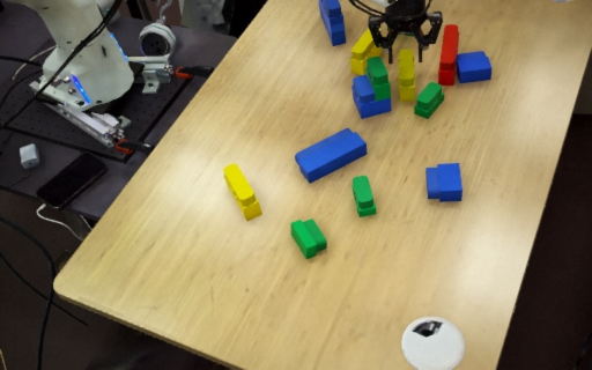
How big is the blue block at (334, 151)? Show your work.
True size: about 13.2 cm
Opposite edges: (300, 169), (362, 138)
Size in pixels = sqrt((362 - 300)^2 + (169 - 138)^2) = 69 px
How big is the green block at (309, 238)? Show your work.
True size: about 6.6 cm
Opposite edges: (298, 220), (317, 252)
Size in pixels = sqrt((317 - 298)^2 + (252 - 220)^2) = 37 px
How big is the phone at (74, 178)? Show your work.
True size: about 14.8 cm
Opposite edges: (45, 204), (99, 158)
Size in pixels = sqrt((99 - 45)^2 + (204 - 158)^2) = 71 px
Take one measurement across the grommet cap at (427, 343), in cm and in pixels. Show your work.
True size: about 8.9 cm
Opposite edges: (403, 343), (463, 343)
Size in pixels = 463 - 403 = 60 px
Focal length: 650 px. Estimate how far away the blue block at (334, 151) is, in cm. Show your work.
Depth = focal length * true size / size in pixels = 650 * 13.2 / 69 = 124.3 cm
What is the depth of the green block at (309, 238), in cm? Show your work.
Depth = focal length * true size / size in pixels = 650 * 6.6 / 37 = 115.9 cm
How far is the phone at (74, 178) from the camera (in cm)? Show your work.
Depth = focal length * true size / size in pixels = 650 * 14.8 / 71 = 135.5 cm
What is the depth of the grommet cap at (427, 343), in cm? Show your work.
Depth = focal length * true size / size in pixels = 650 * 8.9 / 60 = 96.4 cm
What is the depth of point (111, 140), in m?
1.419
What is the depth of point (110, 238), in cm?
121.7
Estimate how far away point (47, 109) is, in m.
1.538
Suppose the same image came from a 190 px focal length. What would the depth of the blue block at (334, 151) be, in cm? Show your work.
Depth = focal length * true size / size in pixels = 190 * 13.2 / 69 = 36.3 cm
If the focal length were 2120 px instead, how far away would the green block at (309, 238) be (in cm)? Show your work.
Depth = focal length * true size / size in pixels = 2120 * 6.6 / 37 = 378.2 cm
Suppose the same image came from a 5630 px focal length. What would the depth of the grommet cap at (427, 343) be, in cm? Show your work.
Depth = focal length * true size / size in pixels = 5630 * 8.9 / 60 = 835.1 cm
